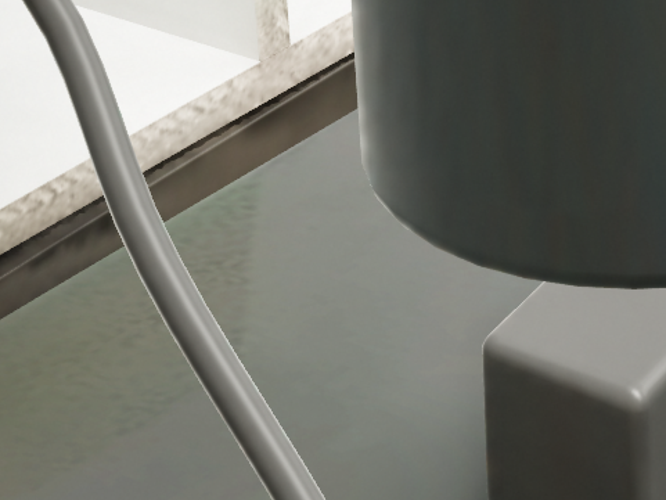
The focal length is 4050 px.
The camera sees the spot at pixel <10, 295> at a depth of 41.2 inches.
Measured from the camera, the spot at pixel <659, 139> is 8.2 inches away.
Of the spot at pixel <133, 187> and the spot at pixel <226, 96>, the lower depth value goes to the spot at pixel <133, 187>.
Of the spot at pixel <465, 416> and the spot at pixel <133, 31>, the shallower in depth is the spot at pixel <465, 416>.
